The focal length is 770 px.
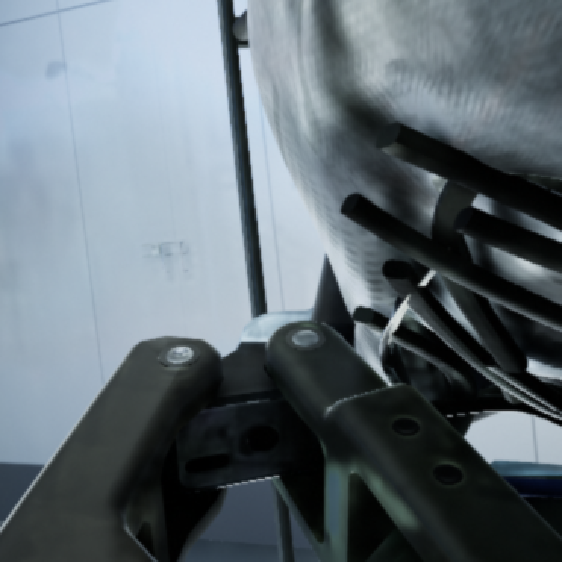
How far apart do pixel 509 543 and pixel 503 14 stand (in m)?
0.050

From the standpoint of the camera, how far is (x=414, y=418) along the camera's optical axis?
0.094 meters

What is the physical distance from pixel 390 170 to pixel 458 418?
0.058 metres

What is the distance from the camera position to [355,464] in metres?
0.094

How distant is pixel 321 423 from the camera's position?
10.3cm

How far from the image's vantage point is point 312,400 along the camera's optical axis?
0.347 ft

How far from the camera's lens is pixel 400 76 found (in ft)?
0.239

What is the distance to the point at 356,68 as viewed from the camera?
7.6cm

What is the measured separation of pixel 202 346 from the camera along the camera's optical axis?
11.8 cm

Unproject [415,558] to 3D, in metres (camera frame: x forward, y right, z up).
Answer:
(0.085, 0.015, -0.030)

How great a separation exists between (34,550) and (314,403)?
1.49 inches

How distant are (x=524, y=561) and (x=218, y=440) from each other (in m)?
0.054

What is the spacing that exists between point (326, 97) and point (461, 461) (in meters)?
0.044

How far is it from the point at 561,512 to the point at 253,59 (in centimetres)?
7.3

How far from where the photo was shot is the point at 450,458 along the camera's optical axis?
3.44 inches

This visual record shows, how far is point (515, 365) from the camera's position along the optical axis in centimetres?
10.9

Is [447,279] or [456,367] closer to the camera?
[447,279]

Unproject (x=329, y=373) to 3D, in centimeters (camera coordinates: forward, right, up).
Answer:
(11.0, 0.7, -1.3)

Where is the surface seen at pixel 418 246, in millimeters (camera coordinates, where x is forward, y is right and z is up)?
(92, 17, 4)
